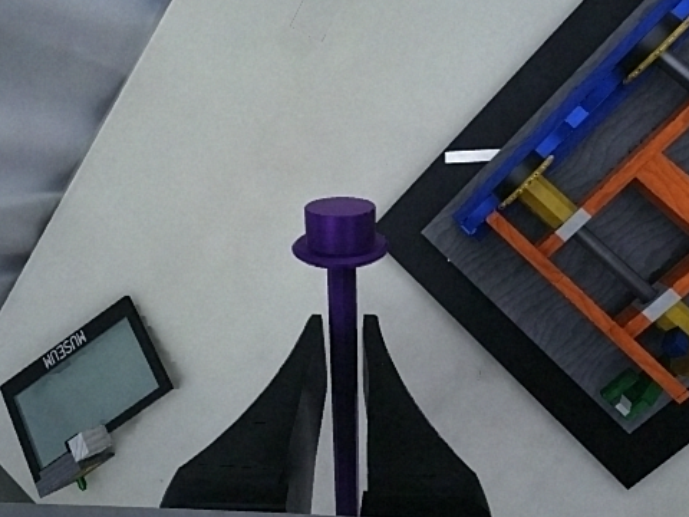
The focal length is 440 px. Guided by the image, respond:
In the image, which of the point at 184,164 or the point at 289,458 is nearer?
the point at 289,458

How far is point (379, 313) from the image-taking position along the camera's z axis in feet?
1.121

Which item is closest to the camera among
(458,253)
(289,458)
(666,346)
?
(289,458)

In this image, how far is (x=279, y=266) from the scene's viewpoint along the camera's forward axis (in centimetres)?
36.3

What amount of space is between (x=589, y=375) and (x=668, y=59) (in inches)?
7.82

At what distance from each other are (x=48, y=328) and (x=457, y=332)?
1.263ft

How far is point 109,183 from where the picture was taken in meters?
0.404

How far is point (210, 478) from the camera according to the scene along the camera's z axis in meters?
0.082

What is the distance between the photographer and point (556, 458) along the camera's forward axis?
0.315 meters

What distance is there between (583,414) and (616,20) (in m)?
0.263

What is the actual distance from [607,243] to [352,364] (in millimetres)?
220

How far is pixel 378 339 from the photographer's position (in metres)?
0.128

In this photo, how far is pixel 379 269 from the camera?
1.106 feet

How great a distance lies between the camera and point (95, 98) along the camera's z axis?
377 millimetres

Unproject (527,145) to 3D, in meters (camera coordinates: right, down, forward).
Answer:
(0.121, -0.074, 0.273)

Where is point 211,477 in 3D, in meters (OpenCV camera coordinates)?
(-0.023, 0.038, 0.082)

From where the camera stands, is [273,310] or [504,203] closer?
[504,203]
